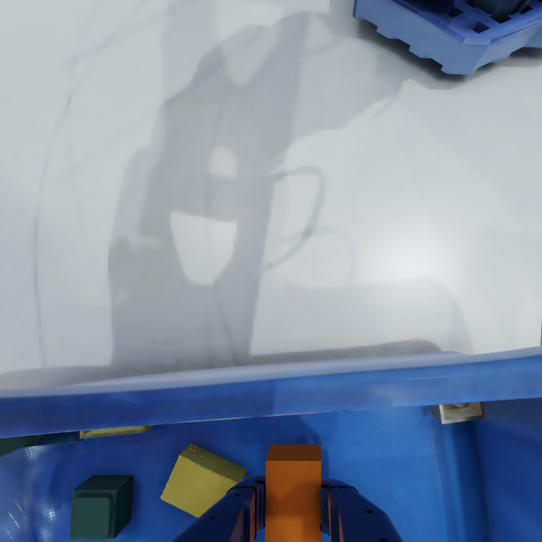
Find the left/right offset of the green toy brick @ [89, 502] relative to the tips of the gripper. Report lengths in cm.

7.7 cm left.

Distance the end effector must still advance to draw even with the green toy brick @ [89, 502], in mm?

About 12 mm.

